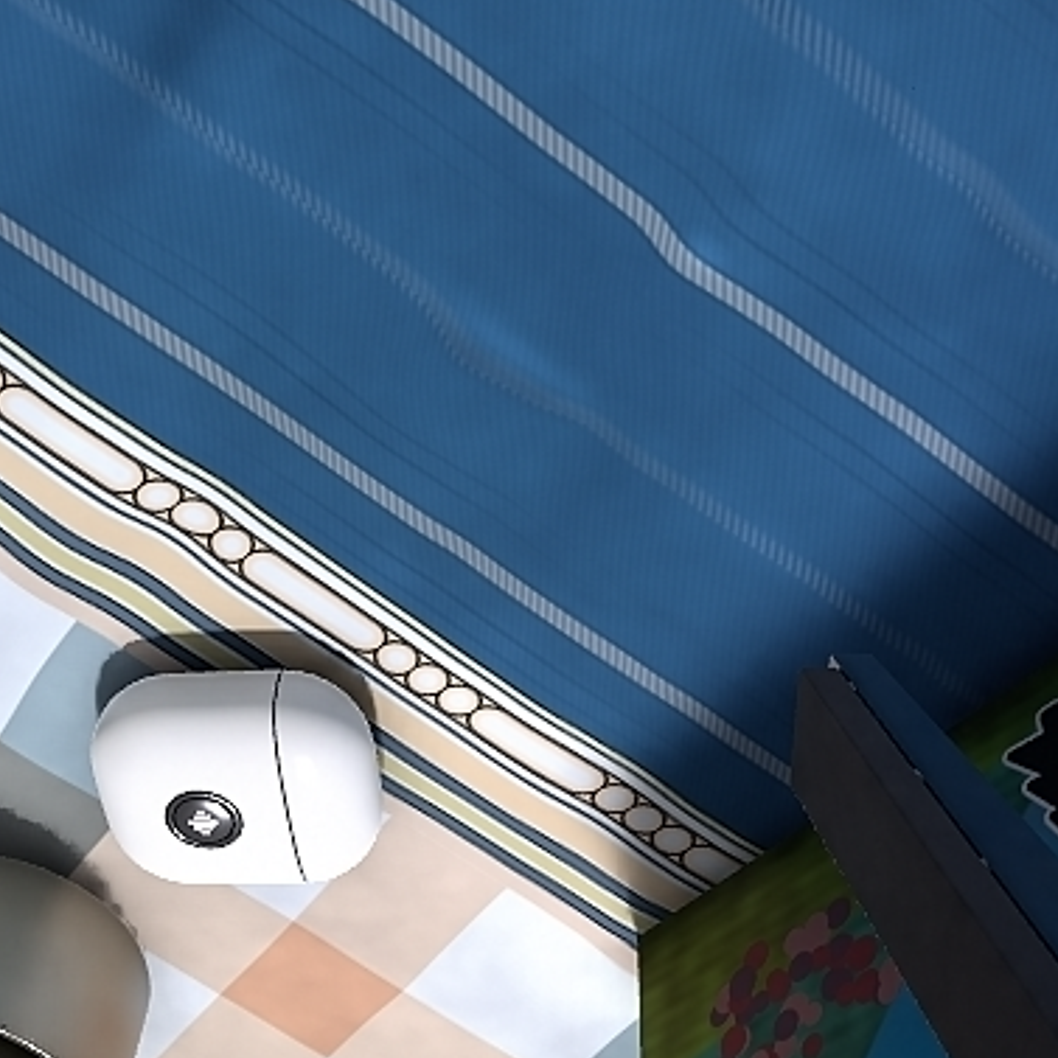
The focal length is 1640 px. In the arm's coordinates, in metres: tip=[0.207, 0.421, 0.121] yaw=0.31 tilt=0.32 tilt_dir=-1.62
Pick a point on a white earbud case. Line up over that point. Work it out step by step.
White earbud case: at (276, 759)
Spot straight below the gripper: (426, 137)
Offset right in the picture ≈ -0.023 m
Offset up in the picture ≈ -0.115 m
Picture right, in the arm's axes = (cos(yaw), sin(yaw)) = (cos(0.31), sin(0.31)) = (0.952, 0.305)
Picture up, in the arm's axes = (-sin(yaw), cos(yaw)) = (-0.305, 0.952)
Move = offset right × picture right + offset up × picture up = -0.023 × (0.952, 0.305) + (-0.115) × (-0.305, 0.952) = (0.013, -0.116) m
New position = tip + move = (0.207, 0.421) + (0.013, -0.116) = (0.220, 0.305) m
Distance to move = √(0.013² + (-0.116)²) = 0.117 m
Lined up already (within 0.02 m)? 0.117 ≥ 0.02, so no
